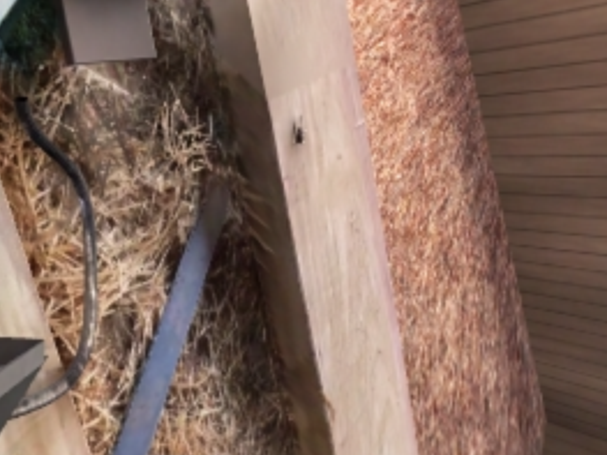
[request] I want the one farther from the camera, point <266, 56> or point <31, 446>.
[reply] point <266, 56>
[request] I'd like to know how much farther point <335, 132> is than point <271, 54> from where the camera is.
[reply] 10.6 centimeters
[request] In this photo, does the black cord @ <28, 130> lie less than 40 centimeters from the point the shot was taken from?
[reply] yes
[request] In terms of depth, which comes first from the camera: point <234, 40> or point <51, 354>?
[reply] point <51, 354>
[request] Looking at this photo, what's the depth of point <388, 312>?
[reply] 65.4 centimeters
